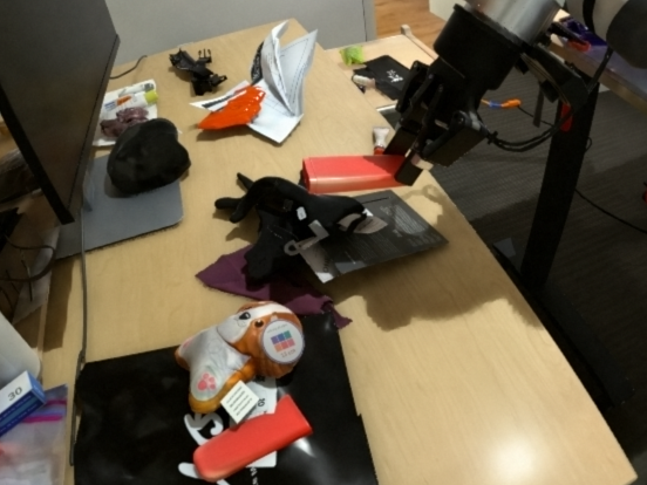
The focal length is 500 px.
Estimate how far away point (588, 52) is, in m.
0.762
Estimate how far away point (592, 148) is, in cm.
181.1
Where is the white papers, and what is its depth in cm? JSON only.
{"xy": [293, 68], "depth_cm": 88.7}
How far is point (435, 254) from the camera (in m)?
0.572
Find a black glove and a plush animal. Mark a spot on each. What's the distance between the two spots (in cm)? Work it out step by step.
Black glove: at (284, 229), depth ~ 58.0 cm
Plush animal: at (231, 342), depth ~ 43.7 cm
Gap in the image plane ~ 11.3 cm
Depth gap = 58.0 - 43.7 = 14.3 cm
Total distance = sqrt(gap in the image plane**2 + depth gap**2) = sqrt(11.3**2 + 14.3**2) = 18.2 cm
